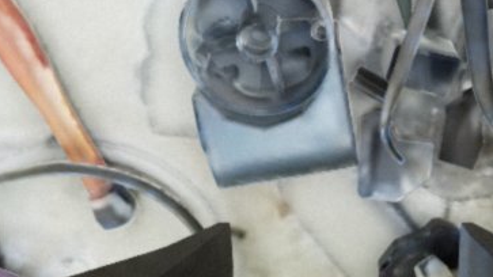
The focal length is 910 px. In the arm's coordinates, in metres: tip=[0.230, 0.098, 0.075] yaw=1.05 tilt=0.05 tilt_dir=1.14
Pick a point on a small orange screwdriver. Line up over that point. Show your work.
Small orange screwdriver: pixel (29, 52)
Where the gripper would land: (339, 145)
Offset right in the image ≈ -0.088 m
Offset up in the image ≈ 0.025 m
Image right, in the arm's axes = (cos(yaw), sin(yaw)) = (cos(1.05), sin(1.05)) = (0.498, 0.867)
Image up, in the arm's axes = (-sin(yaw), cos(yaw)) = (-0.867, 0.498)
Move = offset right × image right + offset up × image up = -0.088 × (0.498, 0.867) + 0.025 × (-0.867, 0.498) = (-0.065, -0.064) m
New position = tip + move = (0.230, 0.098) + (-0.065, -0.064) = (0.165, 0.034) m
Length of the move = √((-0.065)² + (-0.064)²) = 0.091 m
Already lined up (within 0.02 m)? 0.091 ≥ 0.02, so no
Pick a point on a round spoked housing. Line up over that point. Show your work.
Round spoked housing: pixel (266, 56)
Where the gripper would land: (339, 145)
Offset right in the image ≈ -0.019 m
Offset up in the image ≈ 0.026 m
Image right, in the arm's axes = (cos(yaw), sin(yaw)) = (cos(1.05), sin(1.05)) = (0.498, 0.867)
Image up, in the arm's axes = (-sin(yaw), cos(yaw)) = (-0.867, 0.498)
Move = offset right × image right + offset up × image up = -0.019 × (0.498, 0.867) + 0.026 × (-0.867, 0.498) = (-0.032, -0.004) m
New position = tip + move = (0.230, 0.098) + (-0.032, -0.004) = (0.198, 0.094) m
Length of the move = √((-0.032)² + (-0.004)²) = 0.032 m
Already lined up (within 0.02 m)? 0.032 ≥ 0.02, so no
